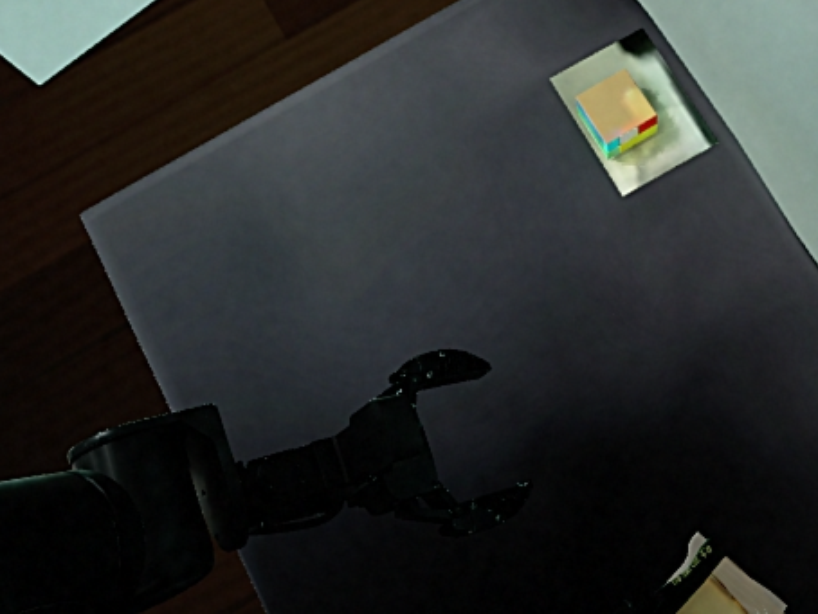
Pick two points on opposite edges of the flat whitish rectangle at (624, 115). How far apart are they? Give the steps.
Physical span ≈ 12.6 cm
Opposite edges: (587, 139), (679, 82)
Span in pixels = √((679 - 587)² + (139 - 82)²) = 108 px
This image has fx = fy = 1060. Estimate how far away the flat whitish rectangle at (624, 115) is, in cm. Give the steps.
Depth = focal length · physical span / span in pixels = 1060 · 12.6 / 108 = 123.7 cm
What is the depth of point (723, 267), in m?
1.19
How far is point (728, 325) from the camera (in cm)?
116.7
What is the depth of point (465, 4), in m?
1.31
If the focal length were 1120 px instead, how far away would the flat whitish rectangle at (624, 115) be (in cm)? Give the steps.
Depth = focal length · physical span / span in pixels = 1120 · 12.6 / 108 = 130.7 cm
